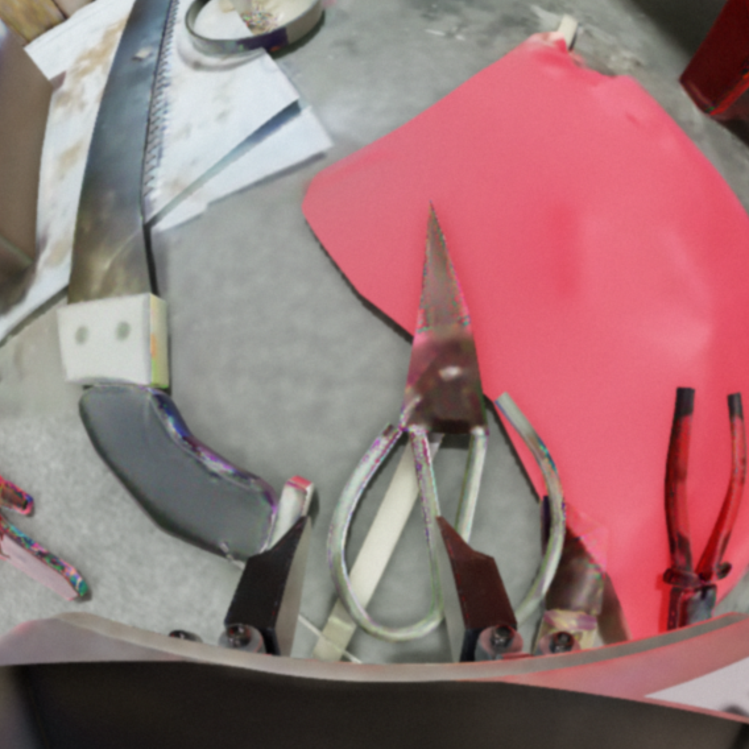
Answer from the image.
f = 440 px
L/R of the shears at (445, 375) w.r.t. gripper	right
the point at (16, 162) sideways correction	0.241 m to the left
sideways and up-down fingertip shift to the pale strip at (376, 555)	0.002 m to the right / 0.054 m down
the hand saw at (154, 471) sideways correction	0.108 m to the left
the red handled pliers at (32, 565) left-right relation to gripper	left
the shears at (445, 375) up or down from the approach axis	up
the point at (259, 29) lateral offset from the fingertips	0.085 m to the left
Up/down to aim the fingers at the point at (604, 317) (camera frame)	up
